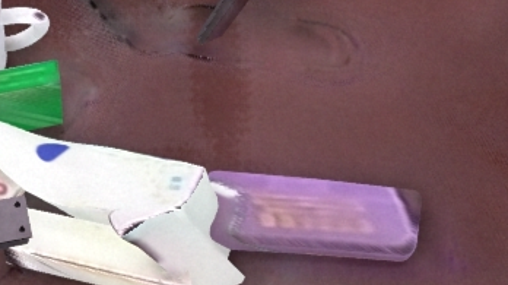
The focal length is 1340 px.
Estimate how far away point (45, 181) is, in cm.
99.1
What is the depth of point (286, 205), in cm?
102.7
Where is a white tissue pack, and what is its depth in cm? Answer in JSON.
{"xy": [86, 174], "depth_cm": 99.5}
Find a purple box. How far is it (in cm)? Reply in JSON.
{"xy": [359, 230], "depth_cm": 102.2}
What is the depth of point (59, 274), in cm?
101.5
